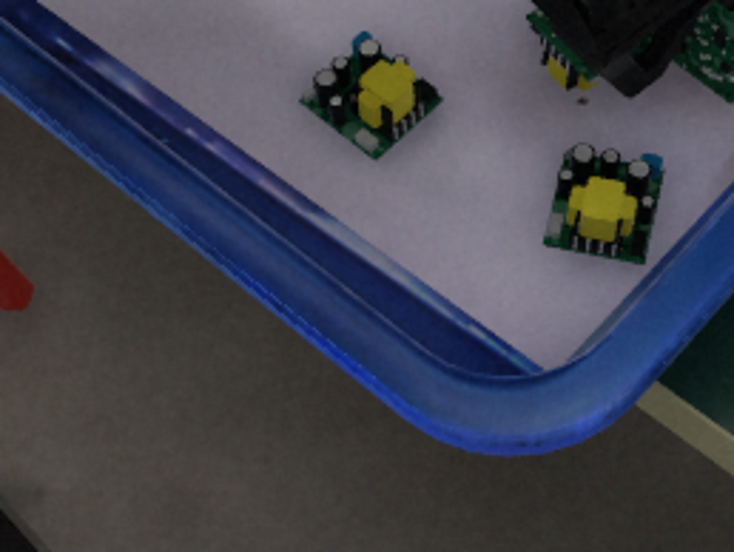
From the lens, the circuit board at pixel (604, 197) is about 0.453 m away.
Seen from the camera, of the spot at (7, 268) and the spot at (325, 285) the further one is the spot at (7, 268).
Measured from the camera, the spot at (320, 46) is 0.515 m away.
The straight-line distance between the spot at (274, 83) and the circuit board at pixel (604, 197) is 0.123 m.
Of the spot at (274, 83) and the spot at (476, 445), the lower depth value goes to the spot at (476, 445).
